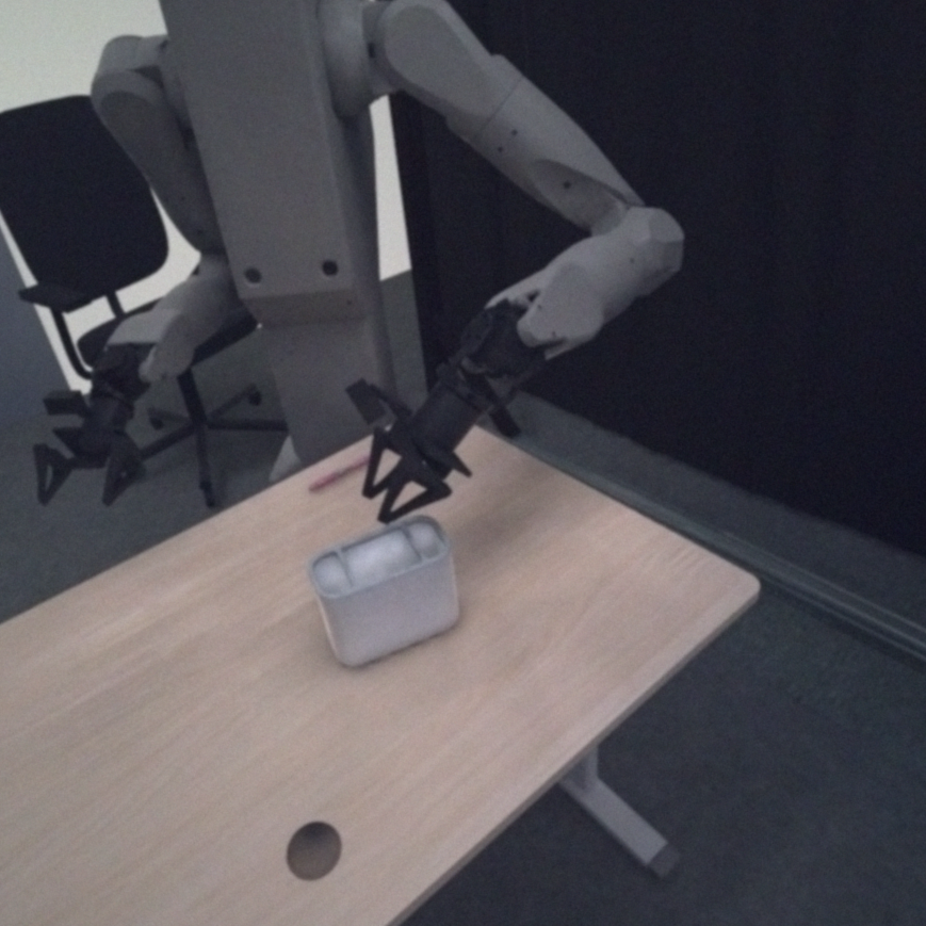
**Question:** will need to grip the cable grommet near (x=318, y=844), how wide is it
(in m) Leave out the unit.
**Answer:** 0.048

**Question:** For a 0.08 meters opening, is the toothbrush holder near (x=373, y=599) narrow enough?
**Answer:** nope

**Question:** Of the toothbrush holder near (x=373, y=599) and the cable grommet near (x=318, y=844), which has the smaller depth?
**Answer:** cable grommet

